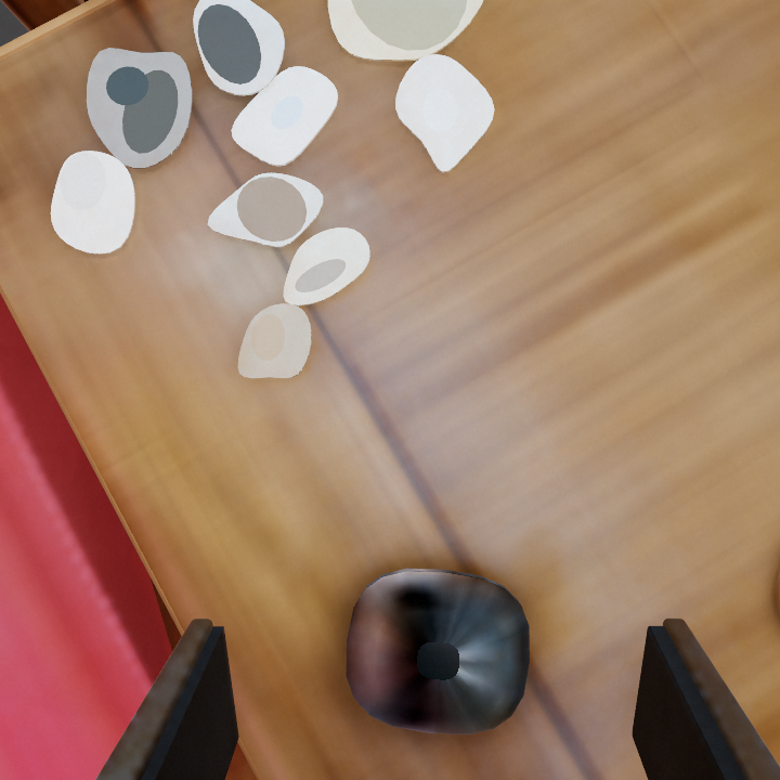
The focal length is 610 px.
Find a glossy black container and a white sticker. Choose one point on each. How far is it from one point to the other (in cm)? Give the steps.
Glossy black container: pixel (436, 635), depth ≈ 16.0 cm
White sticker: pixel (420, 101), depth ≈ 19.8 cm
Offset across the image ≈ 15.8 cm
Depth offset = 19.8 - 16.0 = 3.8 cm
Distance = √(offset across the image² + depth offset²) = √(15.8² + 3.8²) = 16.3 cm
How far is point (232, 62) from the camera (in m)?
0.198
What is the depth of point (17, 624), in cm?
28.6
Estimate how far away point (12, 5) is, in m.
0.407
